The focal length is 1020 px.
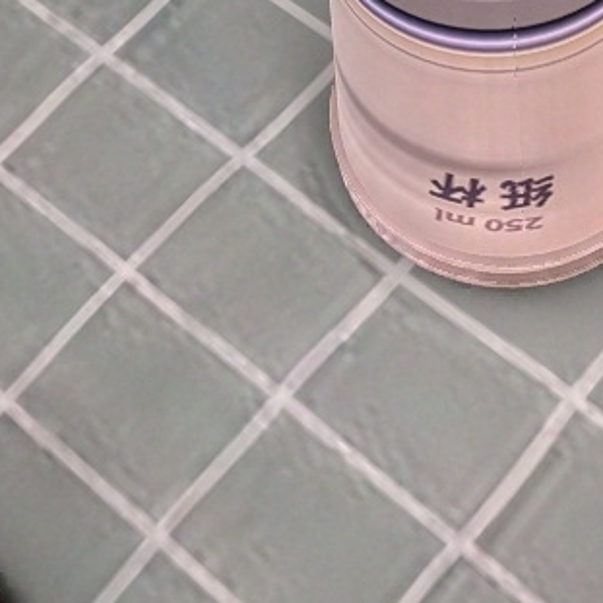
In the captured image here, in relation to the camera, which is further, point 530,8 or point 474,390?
point 474,390

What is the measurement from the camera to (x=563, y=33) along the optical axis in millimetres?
162

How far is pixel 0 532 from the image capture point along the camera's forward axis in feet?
0.705

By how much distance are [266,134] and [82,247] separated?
0.162ft

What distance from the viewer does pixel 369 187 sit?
21.5 centimetres

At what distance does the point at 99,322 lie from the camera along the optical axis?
0.227m

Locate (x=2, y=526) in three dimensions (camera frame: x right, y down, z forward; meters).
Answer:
(-0.061, 0.046, 0.215)

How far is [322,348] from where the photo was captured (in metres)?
0.219

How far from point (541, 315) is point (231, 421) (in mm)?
69

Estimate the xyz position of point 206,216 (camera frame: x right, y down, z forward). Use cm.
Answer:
(-2.2, -1.9, 23.2)

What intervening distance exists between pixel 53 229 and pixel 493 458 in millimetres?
111

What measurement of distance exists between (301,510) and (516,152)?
84 mm

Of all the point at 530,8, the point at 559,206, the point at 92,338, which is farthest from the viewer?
the point at 92,338

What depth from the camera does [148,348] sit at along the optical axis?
0.224 metres

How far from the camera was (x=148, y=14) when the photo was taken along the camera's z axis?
0.252 m

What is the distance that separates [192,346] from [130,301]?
0.018 metres

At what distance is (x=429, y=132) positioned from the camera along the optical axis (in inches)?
7.26

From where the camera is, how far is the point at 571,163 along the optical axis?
0.188m

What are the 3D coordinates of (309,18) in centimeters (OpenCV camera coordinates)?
(0.2, -6.9, 24.6)

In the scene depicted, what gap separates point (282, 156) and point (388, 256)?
1.39 inches

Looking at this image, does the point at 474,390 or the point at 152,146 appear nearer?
the point at 474,390

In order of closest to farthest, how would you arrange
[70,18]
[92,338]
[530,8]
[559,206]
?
[530,8] < [559,206] < [92,338] < [70,18]

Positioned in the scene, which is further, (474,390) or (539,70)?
(474,390)
